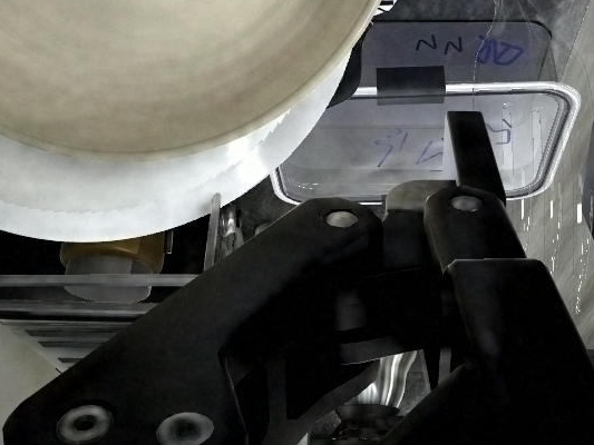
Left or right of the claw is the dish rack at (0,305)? The answer is left.
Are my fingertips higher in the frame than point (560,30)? No.
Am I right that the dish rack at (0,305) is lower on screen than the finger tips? Yes.
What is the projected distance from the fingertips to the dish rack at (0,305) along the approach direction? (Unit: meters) The dish rack at (0,305): 0.095 meters.
